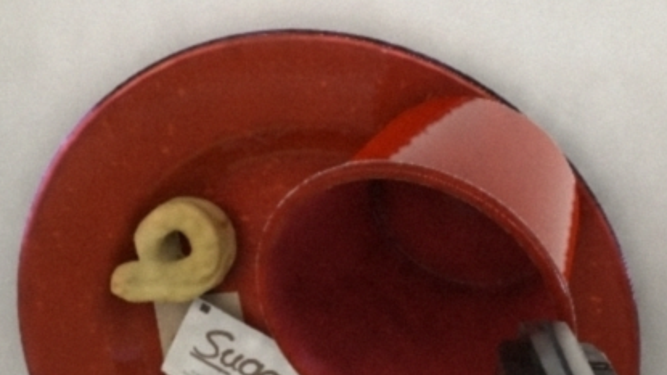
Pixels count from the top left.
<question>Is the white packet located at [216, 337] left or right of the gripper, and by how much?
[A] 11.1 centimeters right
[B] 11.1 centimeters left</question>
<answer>B</answer>
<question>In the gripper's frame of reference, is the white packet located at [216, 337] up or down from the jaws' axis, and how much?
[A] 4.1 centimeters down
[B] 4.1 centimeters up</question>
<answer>A</answer>
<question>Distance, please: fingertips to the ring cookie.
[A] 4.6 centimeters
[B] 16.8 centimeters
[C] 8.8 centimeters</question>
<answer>B</answer>
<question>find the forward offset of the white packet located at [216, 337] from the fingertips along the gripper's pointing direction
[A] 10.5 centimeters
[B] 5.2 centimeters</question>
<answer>A</answer>
